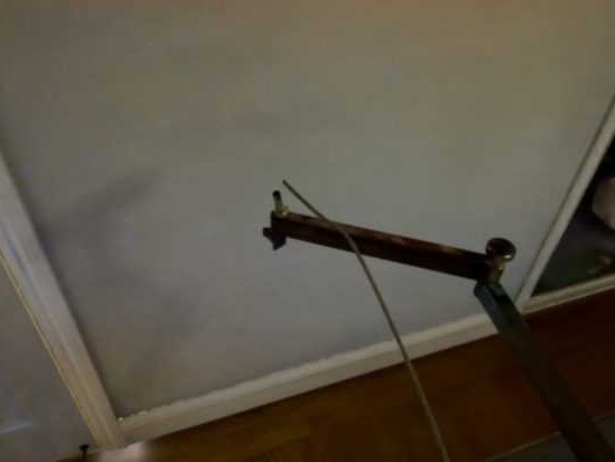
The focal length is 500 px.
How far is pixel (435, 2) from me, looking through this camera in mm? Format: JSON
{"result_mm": 878}

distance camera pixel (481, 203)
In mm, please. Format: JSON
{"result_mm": 1298}

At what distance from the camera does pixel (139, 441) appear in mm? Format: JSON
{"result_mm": 1446}

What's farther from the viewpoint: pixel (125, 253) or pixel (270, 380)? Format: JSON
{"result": "pixel (270, 380)"}

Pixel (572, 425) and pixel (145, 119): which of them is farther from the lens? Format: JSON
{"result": "pixel (145, 119)"}

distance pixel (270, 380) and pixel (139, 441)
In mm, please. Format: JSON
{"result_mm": 413}

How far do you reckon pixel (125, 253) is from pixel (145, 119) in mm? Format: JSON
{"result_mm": 299}

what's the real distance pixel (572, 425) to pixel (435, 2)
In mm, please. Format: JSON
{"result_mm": 727}

